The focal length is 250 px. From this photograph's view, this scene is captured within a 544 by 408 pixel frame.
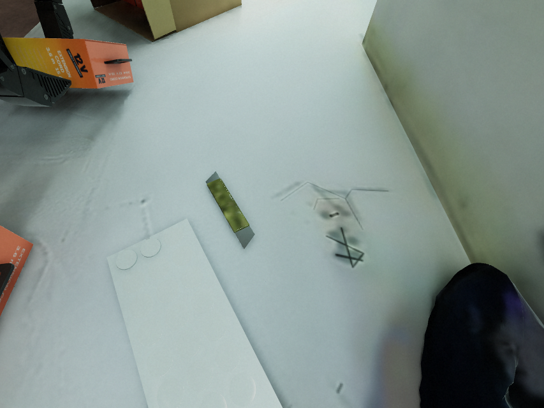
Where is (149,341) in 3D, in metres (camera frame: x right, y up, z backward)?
(-0.099, -0.110, -0.191)

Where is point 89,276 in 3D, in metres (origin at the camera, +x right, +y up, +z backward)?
(-0.168, -0.066, -0.215)

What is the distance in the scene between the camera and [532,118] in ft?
0.67

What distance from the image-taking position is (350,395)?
0.19 meters

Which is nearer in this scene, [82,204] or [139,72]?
[82,204]

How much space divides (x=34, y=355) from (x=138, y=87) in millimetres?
362

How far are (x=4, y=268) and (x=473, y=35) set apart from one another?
465 mm

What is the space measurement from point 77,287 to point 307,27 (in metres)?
0.59

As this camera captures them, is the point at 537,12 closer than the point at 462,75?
Yes

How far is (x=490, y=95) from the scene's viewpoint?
0.24 meters

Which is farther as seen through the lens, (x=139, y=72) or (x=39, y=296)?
(x=139, y=72)

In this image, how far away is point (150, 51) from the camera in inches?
17.10

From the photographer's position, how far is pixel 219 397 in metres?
0.18

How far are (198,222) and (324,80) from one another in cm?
32.0

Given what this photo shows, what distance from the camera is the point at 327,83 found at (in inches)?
16.18

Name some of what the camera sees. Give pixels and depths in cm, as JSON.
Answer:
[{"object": "product box", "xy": [48, 58], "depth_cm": 26.2}, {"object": "white sheet", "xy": [169, 288], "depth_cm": 21.3}, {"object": "olive green cutter blade", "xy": [229, 211], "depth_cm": 26.0}]

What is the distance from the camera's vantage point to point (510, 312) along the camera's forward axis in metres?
0.19

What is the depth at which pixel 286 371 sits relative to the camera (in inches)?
7.54
